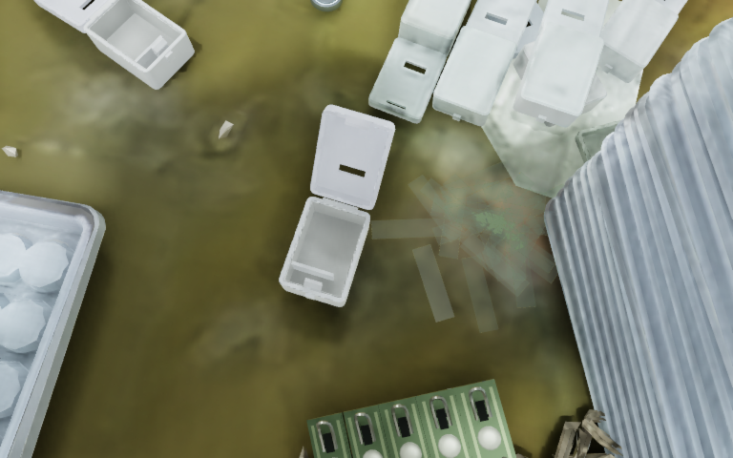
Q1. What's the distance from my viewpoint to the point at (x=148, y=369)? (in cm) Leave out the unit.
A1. 14.0

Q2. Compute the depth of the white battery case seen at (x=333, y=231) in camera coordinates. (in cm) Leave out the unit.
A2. 15.1

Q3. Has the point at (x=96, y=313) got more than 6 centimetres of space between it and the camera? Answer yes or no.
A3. Yes.

